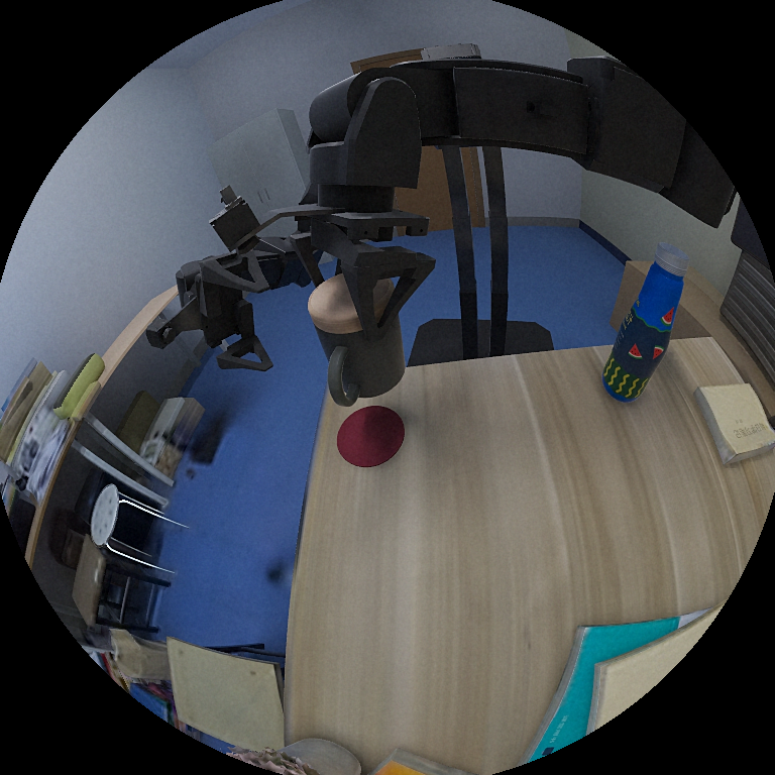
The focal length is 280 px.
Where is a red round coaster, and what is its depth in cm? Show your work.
Location: (370, 446)
Opposite edges: (346, 461), (395, 411)
Size in pixels = √((395 − 346)² + (461 − 411)²) = 70 px
Actual size ≈ 9.3 cm
Depth = focal length × actual size ÷ size in pixels = 280 × 9.3 ÷ 70 = 37.2 cm
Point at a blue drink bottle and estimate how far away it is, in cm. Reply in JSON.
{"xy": [639, 339], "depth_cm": 21.9}
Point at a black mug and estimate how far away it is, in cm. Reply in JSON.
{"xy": [337, 339], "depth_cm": 22.1}
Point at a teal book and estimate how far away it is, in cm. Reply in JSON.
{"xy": [583, 630], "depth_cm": 13.6}
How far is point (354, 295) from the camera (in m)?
0.174
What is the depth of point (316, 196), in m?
0.457
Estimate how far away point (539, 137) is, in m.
0.120
